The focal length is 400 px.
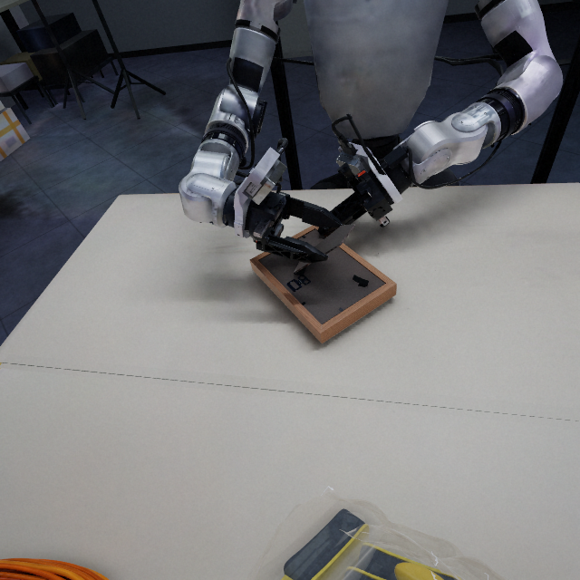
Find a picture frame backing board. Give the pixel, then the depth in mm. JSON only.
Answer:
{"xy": [347, 276], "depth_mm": 521}

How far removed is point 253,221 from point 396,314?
21.3 cm

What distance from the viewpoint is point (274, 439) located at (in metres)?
0.416

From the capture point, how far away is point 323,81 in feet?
2.180

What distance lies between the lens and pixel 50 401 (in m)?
0.492

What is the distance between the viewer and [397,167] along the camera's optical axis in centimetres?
51.9

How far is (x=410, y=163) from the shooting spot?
50.4cm

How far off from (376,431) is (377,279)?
0.191 metres

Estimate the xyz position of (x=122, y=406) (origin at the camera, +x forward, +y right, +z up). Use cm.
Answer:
(47.1, -19.8, -13.8)

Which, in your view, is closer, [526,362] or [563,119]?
[526,362]

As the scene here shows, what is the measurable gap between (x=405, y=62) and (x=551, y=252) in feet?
1.170

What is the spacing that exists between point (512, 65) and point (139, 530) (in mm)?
735

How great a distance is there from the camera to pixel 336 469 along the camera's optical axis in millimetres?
386

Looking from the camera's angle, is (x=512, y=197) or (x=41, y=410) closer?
(x=41, y=410)

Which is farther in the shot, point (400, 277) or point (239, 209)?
point (400, 277)

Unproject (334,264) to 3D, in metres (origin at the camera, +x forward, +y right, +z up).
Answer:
(0.541, 0.061, 0.035)

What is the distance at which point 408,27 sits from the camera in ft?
1.870

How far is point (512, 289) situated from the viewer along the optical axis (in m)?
0.501
